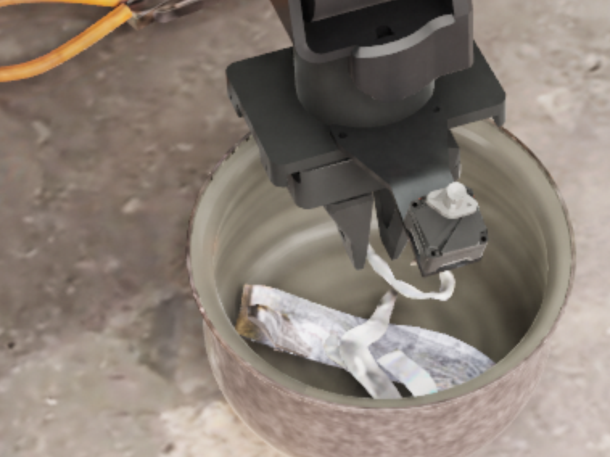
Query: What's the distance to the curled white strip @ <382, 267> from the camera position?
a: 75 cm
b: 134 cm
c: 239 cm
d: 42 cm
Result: b
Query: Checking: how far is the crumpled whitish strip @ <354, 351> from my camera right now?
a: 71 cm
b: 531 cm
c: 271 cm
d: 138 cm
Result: d
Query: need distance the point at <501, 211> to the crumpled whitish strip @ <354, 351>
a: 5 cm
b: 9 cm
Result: b
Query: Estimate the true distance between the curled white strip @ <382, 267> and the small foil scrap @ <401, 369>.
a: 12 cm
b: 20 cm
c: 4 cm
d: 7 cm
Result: d
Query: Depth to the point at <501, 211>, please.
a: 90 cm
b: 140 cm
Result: b
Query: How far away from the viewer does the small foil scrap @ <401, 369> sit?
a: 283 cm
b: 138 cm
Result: b
